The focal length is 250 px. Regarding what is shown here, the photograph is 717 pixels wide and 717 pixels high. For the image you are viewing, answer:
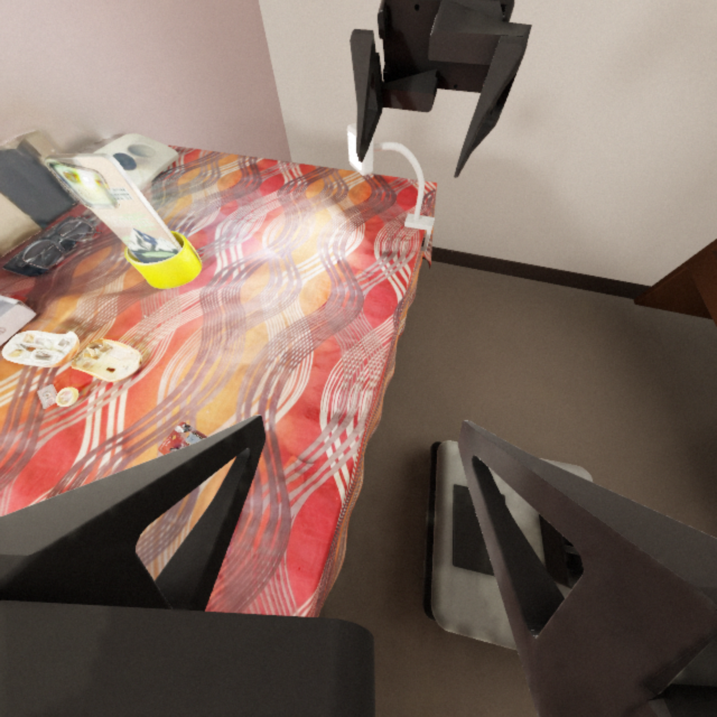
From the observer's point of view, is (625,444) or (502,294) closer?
(625,444)

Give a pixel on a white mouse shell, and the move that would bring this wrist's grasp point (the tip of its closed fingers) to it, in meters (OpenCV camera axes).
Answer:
[17,351], offset (-0.477, -0.042, 0.231)

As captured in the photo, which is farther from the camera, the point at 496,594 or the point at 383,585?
the point at 383,585

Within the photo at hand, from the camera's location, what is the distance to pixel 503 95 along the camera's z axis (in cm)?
21.3

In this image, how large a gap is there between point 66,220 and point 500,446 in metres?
0.849

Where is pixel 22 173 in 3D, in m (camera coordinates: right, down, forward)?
(-0.651, -0.360, 0.479)

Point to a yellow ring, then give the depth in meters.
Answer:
(157,277), 0.405 meters

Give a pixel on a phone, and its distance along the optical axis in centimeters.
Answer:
(112,206), 33.5 centimeters

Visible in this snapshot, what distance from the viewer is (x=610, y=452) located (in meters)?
0.977

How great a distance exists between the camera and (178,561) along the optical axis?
78 mm

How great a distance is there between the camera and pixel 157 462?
66mm

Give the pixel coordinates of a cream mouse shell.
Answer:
(95,354)

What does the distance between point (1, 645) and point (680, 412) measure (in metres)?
1.754

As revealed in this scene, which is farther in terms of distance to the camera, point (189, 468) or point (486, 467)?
point (486, 467)

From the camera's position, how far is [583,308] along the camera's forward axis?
133.7 cm

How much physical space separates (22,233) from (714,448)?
2.213 meters

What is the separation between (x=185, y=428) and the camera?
298 mm

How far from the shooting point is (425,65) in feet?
0.759

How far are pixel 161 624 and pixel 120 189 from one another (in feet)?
1.567

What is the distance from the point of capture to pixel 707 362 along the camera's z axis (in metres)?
1.167

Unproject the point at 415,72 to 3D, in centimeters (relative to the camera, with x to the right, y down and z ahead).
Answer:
(5.5, -27.7, 23.9)
